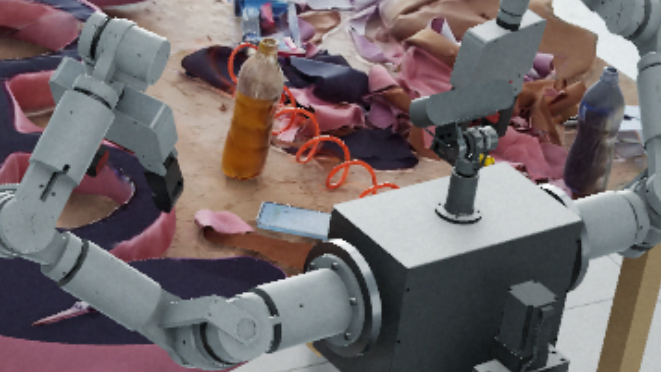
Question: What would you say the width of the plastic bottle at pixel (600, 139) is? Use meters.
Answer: 0.07

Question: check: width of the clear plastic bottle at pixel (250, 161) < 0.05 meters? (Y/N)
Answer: N

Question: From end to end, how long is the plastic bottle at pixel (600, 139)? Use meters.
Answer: 0.24

